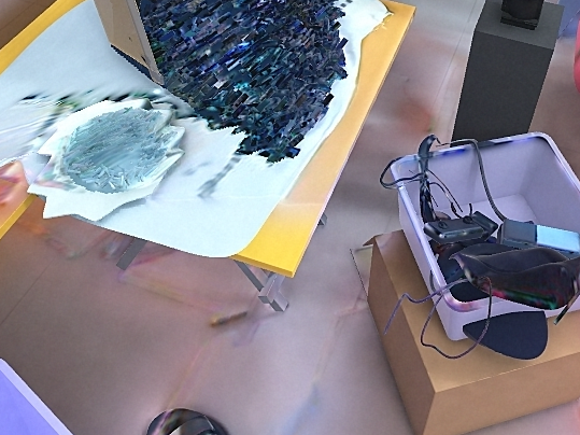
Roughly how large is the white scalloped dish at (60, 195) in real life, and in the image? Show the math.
Real span ~ 20.0 cm
Edges: (31, 193), (169, 125)
Span in the image = sqrt((169 - 31)**2 + (193 - 125)**2) = 154 px
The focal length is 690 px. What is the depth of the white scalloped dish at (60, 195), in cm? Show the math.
Distance from the camera = focal length * real span / span in the image = 690 * 20.0 / 154 = 89.6 cm
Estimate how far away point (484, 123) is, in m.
1.34
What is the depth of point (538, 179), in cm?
123.8
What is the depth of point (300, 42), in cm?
112.2
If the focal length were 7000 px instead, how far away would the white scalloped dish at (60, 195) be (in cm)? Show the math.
Distance from the camera = focal length * real span / span in the image = 7000 * 20.0 / 154 = 909.1 cm
